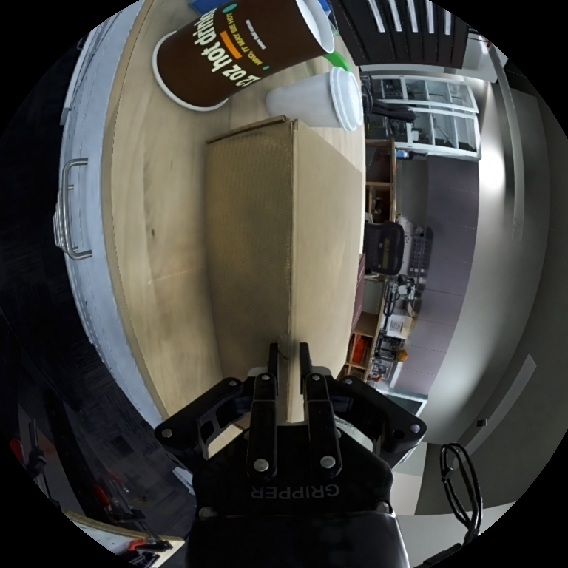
The gripper, to aim squarely at the spot at (342,364), must move in the image down.
Distance from the claw tips to the spot at (317,89) is estimated at 25.3 cm.
The in-plane displacement between the gripper axis and the spot at (287,92) amounts to 0.0 cm to the left and 25.0 cm up.
Along the gripper's pointing direction, the spot at (342,364) lies ahead of the fingertips by 15.5 cm.
Lining my fingers up with the spot at (342,364) takes a sideways move of 9.6 cm to the right.
